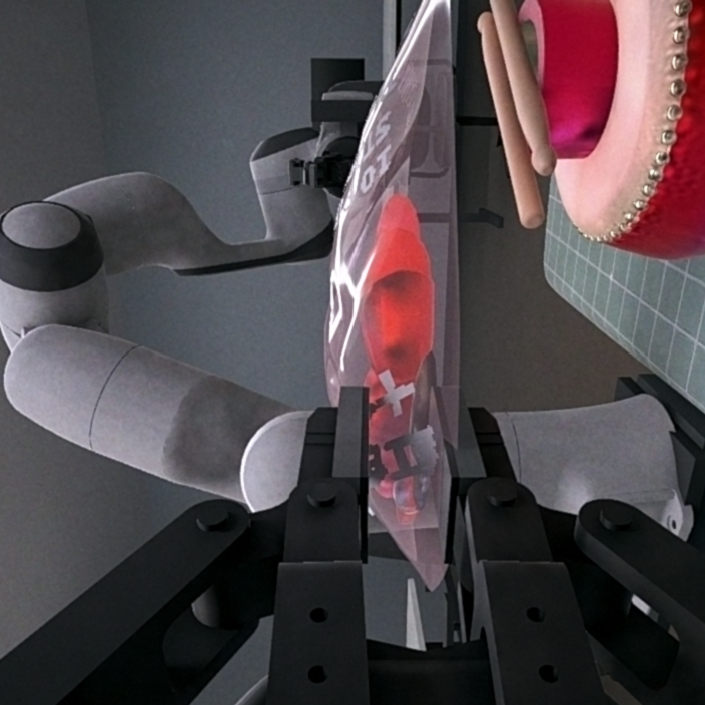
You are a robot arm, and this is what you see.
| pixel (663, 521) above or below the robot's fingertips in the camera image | Below. |
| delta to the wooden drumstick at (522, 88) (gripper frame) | Right: 0.09 meters; up: 0.04 meters; forward: 0.32 meters. |
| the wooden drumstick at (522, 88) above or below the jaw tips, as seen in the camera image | Above. |
